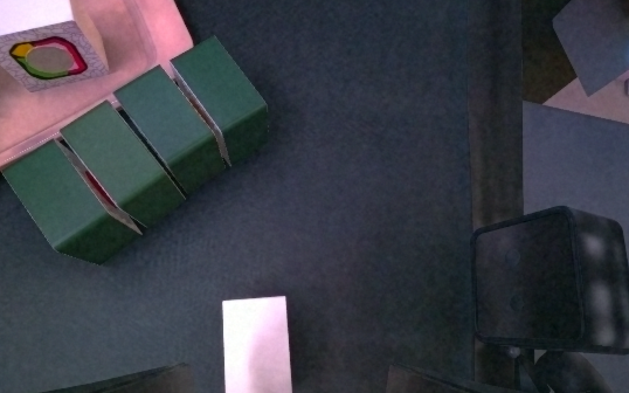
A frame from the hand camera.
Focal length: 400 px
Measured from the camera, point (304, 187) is 7.2 in away.
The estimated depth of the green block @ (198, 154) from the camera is 5.9 in.
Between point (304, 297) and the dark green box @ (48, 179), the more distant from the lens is point (304, 297).
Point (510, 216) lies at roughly 7.5 in from the camera.
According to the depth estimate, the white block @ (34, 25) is 5.9 in from the camera.
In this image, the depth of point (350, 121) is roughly 7.7 in.
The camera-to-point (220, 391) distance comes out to 6.1 in.
